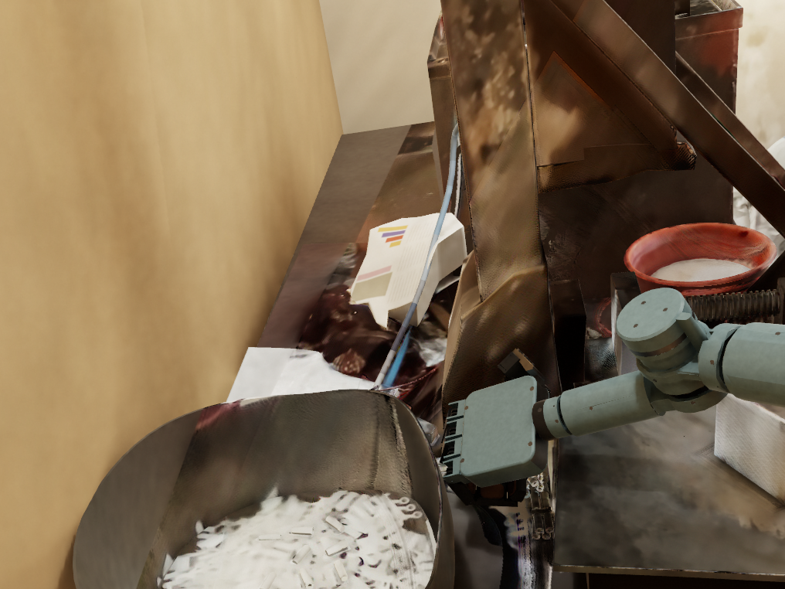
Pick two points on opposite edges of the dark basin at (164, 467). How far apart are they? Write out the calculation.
Actual span: about 36.5 cm
Edges: (75, 586), (454, 538)
Span in pixels = sqrt((454 - 75)^2 + (586 - 538)^2) = 382 px
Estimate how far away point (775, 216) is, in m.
0.91
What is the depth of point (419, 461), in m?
1.02
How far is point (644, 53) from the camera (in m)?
0.84
